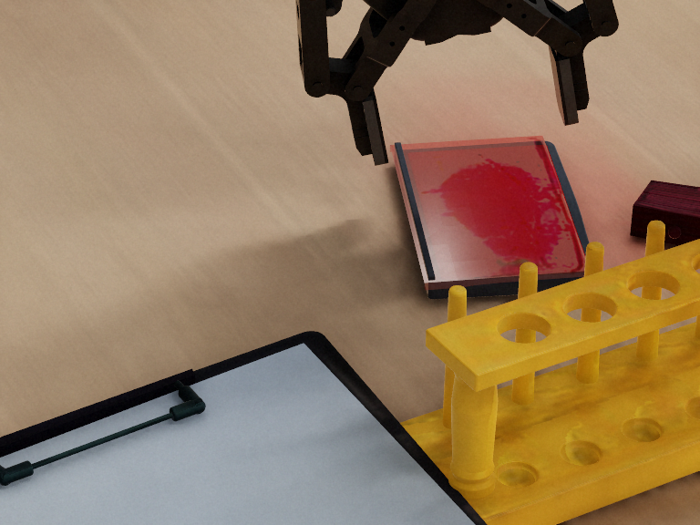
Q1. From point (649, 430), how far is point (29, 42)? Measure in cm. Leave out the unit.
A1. 47

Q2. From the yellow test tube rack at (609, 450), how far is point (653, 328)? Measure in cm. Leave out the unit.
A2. 7

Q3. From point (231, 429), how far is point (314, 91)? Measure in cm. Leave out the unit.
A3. 19

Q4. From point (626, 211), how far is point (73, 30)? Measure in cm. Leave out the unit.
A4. 34

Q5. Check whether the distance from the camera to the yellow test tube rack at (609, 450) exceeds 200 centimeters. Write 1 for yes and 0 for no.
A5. 0

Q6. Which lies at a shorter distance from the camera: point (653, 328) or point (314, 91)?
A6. point (653, 328)

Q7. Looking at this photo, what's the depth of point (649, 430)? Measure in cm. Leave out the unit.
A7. 119

